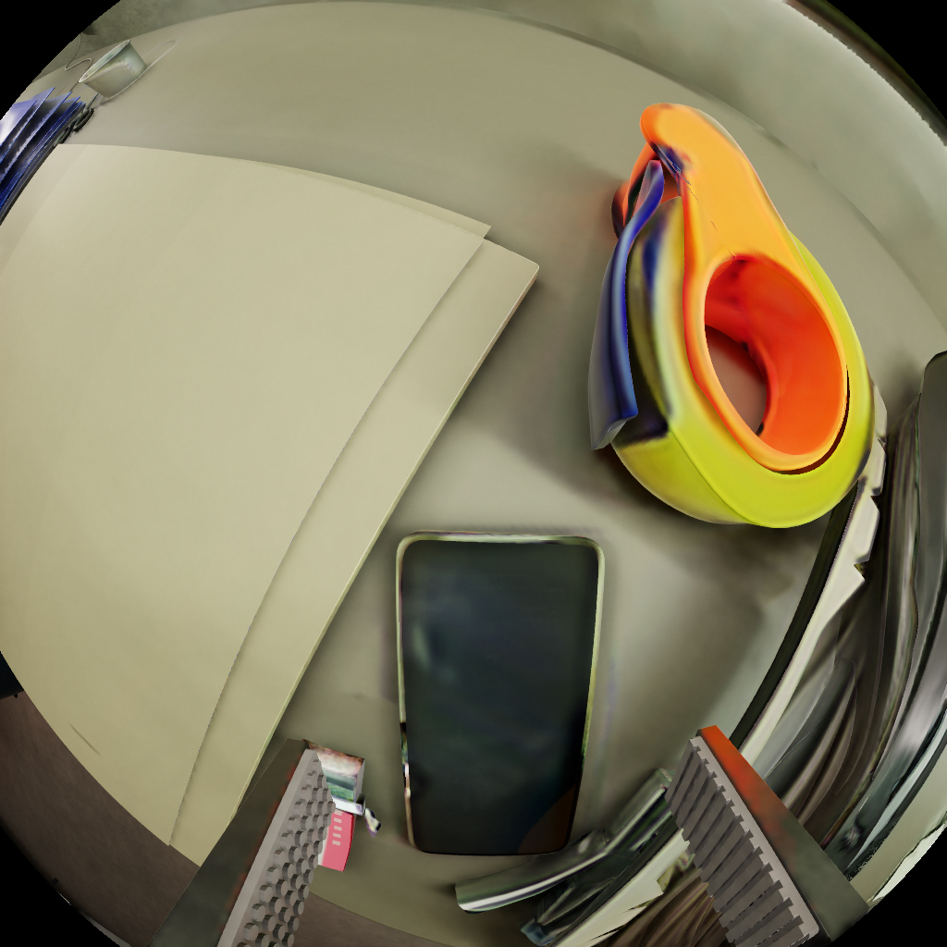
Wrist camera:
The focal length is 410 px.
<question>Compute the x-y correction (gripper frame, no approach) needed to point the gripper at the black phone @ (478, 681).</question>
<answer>Move 0.005 metres left and 0.021 metres down.</answer>
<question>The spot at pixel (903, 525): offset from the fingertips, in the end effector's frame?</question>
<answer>You'd move 0.202 metres right, 0.034 metres up and 0.044 metres forward.</answer>
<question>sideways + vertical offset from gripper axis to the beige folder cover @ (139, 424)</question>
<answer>Shift 0.167 metres left and 0.078 metres up.</answer>
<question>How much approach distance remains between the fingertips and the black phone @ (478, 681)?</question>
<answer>The black phone @ (478, 681): 0.058 metres.</answer>
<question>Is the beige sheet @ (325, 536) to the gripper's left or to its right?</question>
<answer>left</answer>
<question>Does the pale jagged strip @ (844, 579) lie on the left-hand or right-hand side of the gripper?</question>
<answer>Easy: right.</answer>
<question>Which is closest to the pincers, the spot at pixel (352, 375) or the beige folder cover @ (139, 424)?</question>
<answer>That would be the spot at pixel (352, 375).</answer>
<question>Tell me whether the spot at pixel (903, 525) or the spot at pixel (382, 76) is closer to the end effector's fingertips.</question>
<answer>The spot at pixel (903, 525) is nearer.</answer>
